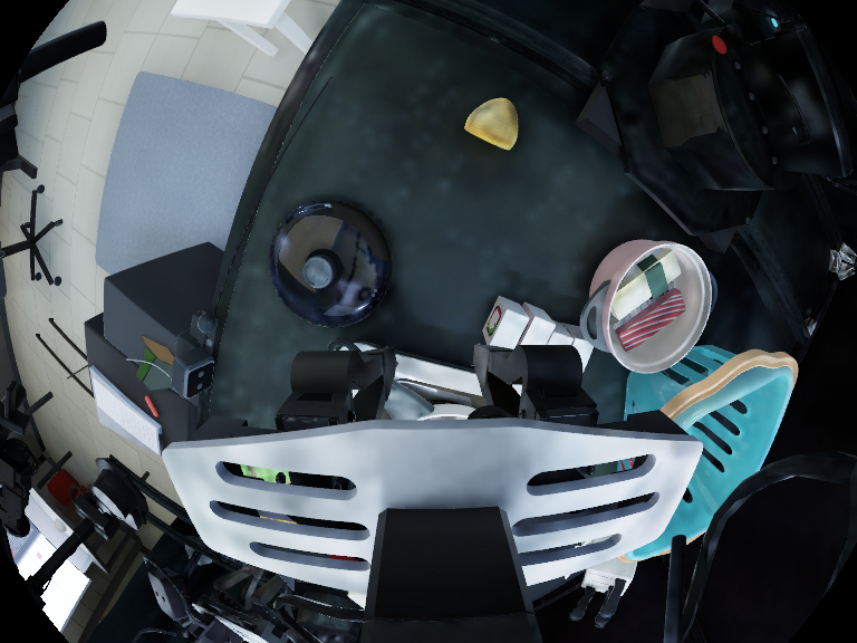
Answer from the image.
[INFO] the dark round lid offset left or right of the fingertips: Left 0.083 m
[INFO] gripper approach distance the red-white striped block at pixel (631, 338): 0.079 m
[INFO] offset from gripper axis to the point at (537, 219): Right 0.088 m and up 0.085 m
[INFO] shift to point the gripper at the point at (693, 534): Right 0.317 m and down 0.247 m
[INFO] sideways move to the red-white striped block at pixel (631, 338): Right 0.179 m
[INFO] the point at (330, 255) left-right offset from the jaws: Left 0.083 m
